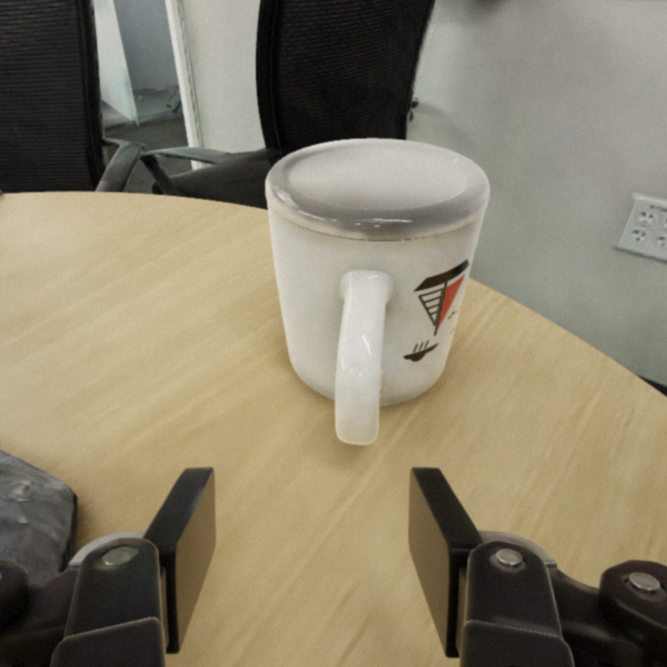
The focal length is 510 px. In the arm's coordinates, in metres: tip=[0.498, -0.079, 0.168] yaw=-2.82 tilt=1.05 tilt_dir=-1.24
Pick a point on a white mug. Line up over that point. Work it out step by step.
White mug: pixel (393, 224)
Going straight down, the gripper lands at: (316, 624)
Error right in the picture ≈ 0.029 m
Error up in the picture ≈ 0.095 m
Picture right, in the arm's axes = (cos(yaw), sin(yaw)) = (cos(-2.82), sin(-2.82)) = (-0.949, -0.316)
Picture up, in the arm's axes = (-sin(yaw), cos(yaw)) = (0.316, -0.949)
Move = error right * picture right + error up * picture up = 0.029 * (-0.949, -0.316) + 0.095 * (0.316, -0.949) = (0.002, -0.099) m
New position = tip + move = (0.498, -0.079) + (0.002, -0.099) = (0.500, -0.178) m
Length of the move = sqrt(0.002^2 + (-0.099)^2) = 0.099 m
Already lined up (within 0.02 m)? 0.099 >= 0.02, so no
